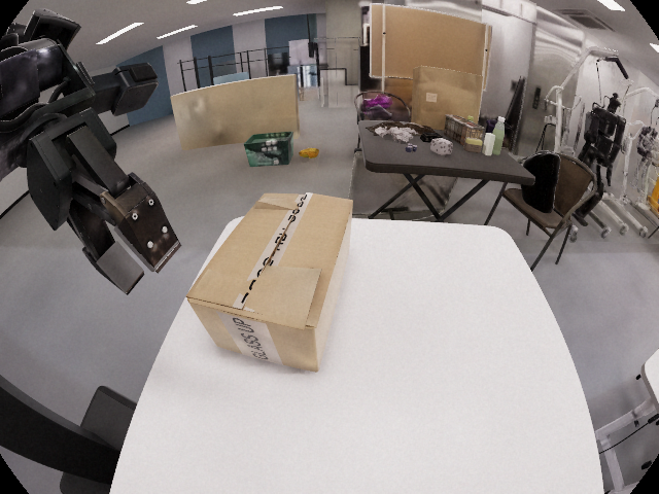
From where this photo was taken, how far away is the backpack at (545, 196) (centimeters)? Approximately 117.5 cm.
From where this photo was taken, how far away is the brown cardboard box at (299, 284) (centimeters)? Approximately 25.3 cm.
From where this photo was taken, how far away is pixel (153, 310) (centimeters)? Approximately 131.1 cm.
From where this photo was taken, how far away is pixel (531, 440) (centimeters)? Approximately 18.9 cm.
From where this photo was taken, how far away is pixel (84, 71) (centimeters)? Approximately 11.7 cm.
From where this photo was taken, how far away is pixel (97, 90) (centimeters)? Approximately 13.2 cm.
